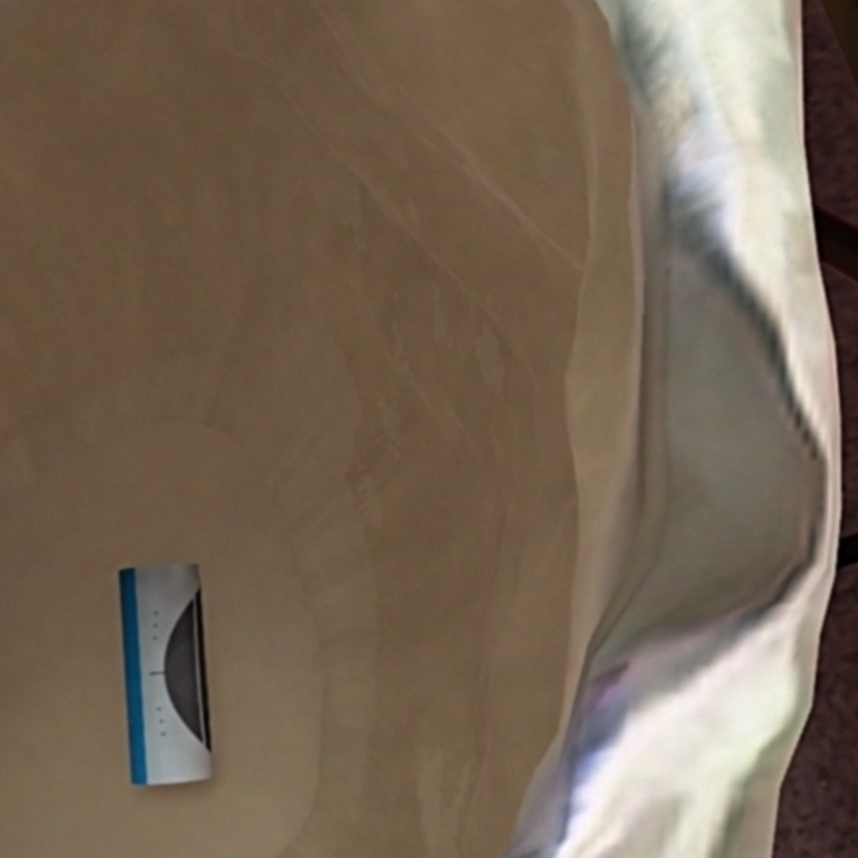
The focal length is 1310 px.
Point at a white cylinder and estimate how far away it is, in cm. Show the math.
Position in the image: (170, 608)
Endpoints: (159, 565), (172, 783)
Size in the image = √((172 − 159)² + (783 − 565)²) = 218 px
Physical size ≈ 12.3 cm
Depth = focal length × physical size / size in the image = 1310 × 12.3 / 218 = 73.9 cm
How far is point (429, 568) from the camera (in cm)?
68.7
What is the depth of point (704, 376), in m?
0.171
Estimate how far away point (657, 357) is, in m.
0.174
